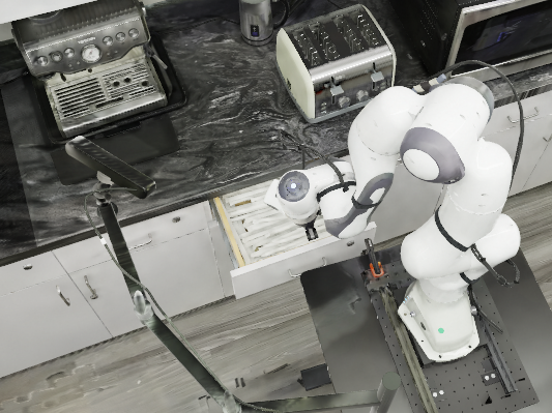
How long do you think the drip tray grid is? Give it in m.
0.27 m
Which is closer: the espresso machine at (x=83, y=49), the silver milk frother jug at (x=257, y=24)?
the espresso machine
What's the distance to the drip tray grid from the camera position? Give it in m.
1.91 m
